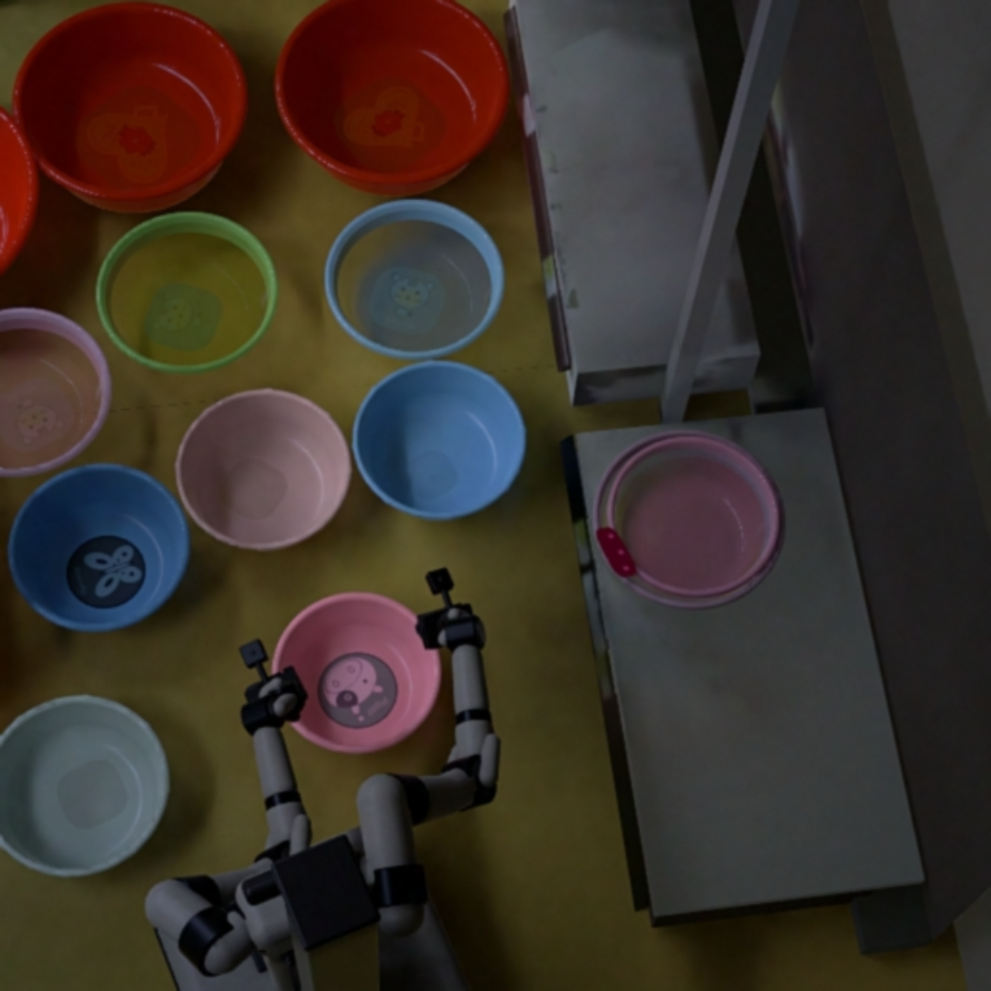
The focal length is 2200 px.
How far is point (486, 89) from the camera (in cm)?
482.4
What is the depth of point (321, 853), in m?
2.95
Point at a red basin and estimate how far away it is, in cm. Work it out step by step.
Pixel: (401, 107)
Opposite edges: (275, 98), (509, 98)
Size in the image = 509 - 275 = 234 px
Physical size: about 49.7 cm
Depth = focal length * physical size / size in the image = 2200 * 49.7 / 234 = 467.3 cm
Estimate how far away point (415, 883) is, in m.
3.51
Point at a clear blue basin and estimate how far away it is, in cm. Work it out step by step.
Pixel: (434, 284)
Opposite edges: (325, 280), (504, 280)
Size in the image = 504 - 325 = 179 px
Physical size: about 37.1 cm
Depth = focal length * physical size / size in the image = 2200 * 37.1 / 179 = 456.0 cm
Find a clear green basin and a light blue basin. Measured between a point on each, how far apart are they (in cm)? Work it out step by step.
Clear green basin: pixel (166, 296), depth: about 465.9 cm
Light blue basin: pixel (414, 442), depth: about 454.9 cm
Gap across the image: about 61.3 cm
Depth gap = 465.9 - 454.9 = 11.0 cm
Straight-line distance = sqrt(gap across the image^2 + depth gap^2) = sqrt(61.3^2 + 11.0^2) = 62.3 cm
